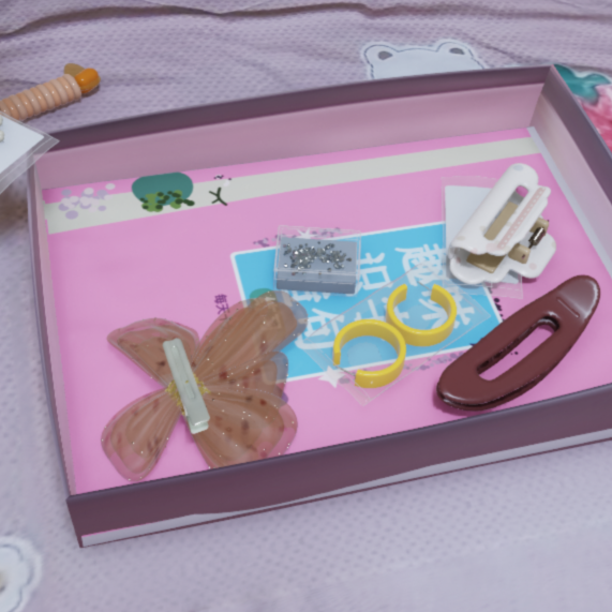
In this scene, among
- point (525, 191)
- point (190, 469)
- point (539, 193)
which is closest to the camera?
point (190, 469)

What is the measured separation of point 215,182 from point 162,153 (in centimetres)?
3.5

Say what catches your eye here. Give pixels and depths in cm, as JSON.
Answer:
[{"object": "shallow open box", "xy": [279, 478], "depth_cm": 51.6}, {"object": "orange ribbed hair clip", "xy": [35, 96], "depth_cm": 68.5}, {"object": "maroon hair clip", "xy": [473, 394], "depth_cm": 55.0}, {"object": "brown bow hair clip", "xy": [232, 426], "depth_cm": 53.8}, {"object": "small gray case", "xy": [323, 255], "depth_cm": 60.6}]

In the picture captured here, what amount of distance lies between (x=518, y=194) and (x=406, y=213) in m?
0.067

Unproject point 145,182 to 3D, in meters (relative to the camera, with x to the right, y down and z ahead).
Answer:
(-0.093, -0.072, 0.664)

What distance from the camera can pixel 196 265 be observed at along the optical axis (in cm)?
62.3

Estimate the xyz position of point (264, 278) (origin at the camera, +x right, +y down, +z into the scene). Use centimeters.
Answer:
(-2.3, -1.5, 61.8)

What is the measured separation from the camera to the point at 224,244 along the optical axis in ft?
2.078

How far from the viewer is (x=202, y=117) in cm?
65.5

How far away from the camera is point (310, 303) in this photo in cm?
60.8

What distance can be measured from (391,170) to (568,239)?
11.3 cm

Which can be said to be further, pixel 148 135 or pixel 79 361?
pixel 148 135

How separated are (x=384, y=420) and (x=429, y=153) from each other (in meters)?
0.201

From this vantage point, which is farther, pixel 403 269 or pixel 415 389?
pixel 403 269

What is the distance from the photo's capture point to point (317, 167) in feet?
2.223

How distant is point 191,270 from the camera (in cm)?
62.0

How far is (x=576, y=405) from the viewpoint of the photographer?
53.3 cm

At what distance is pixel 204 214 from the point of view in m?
0.648
